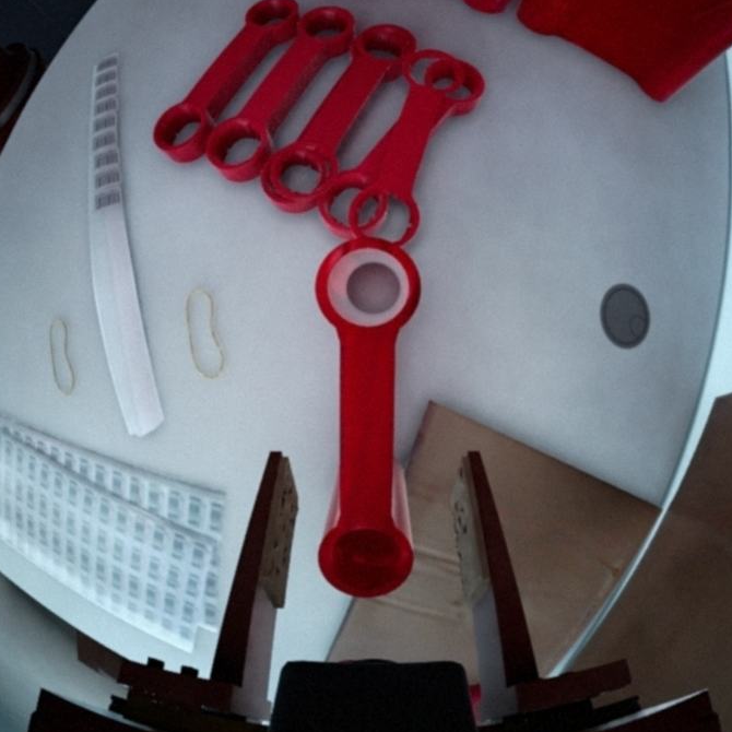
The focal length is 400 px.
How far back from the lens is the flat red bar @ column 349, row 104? 210 millimetres
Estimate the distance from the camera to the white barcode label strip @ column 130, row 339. 234 millimetres
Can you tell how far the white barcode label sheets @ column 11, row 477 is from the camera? 240 millimetres
